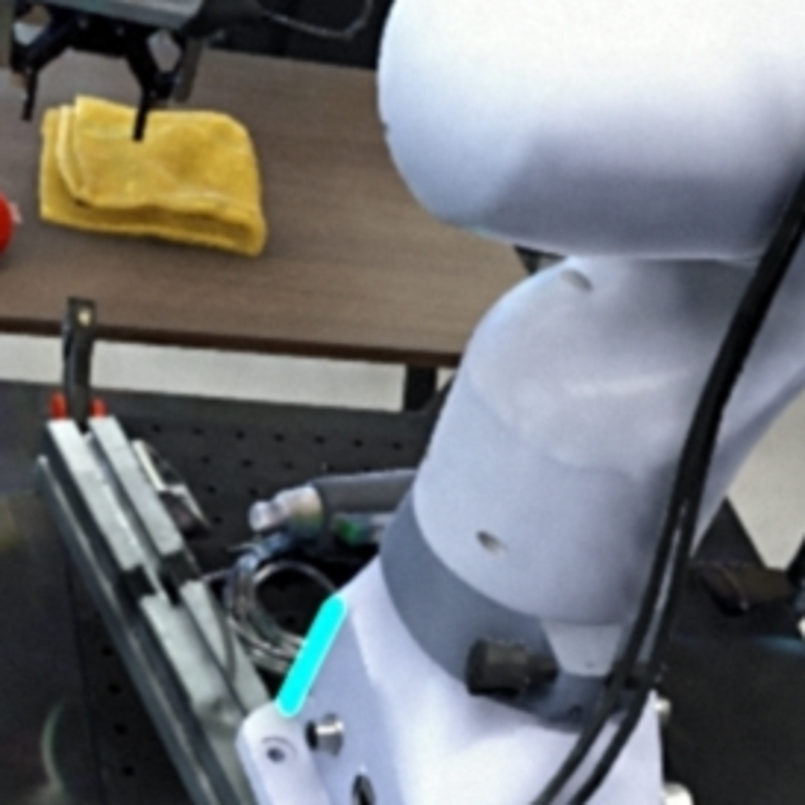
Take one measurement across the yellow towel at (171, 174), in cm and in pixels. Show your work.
True size ≈ 17.5 cm
Endpoints: (41, 154), (261, 188)
Size in pixels = √((261 − 41)² + (188 − 154)²) = 223 px
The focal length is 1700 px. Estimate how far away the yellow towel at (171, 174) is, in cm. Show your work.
Depth = focal length × true size / size in pixels = 1700 × 17.5 / 223 = 133.4 cm
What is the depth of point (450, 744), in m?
0.643
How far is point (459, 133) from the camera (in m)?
0.494
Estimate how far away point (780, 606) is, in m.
1.018
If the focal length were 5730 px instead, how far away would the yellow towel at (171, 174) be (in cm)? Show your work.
Depth = focal length × true size / size in pixels = 5730 × 17.5 / 223 = 449.7 cm
